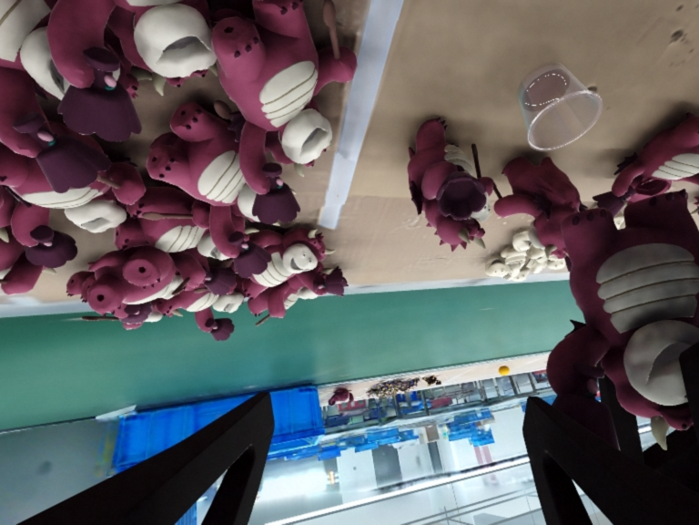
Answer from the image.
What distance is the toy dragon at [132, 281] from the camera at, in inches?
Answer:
The camera is 8.5 inches from the toy dragon at [132, 281].
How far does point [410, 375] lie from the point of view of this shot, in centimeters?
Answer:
103.7 centimeters, roughly.
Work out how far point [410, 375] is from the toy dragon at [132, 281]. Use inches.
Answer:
The distance is about 36.7 inches.
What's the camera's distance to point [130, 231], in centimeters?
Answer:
Depth: 22.0 centimeters.
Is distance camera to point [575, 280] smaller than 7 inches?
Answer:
Yes.
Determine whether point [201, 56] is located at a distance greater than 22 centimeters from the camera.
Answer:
No.
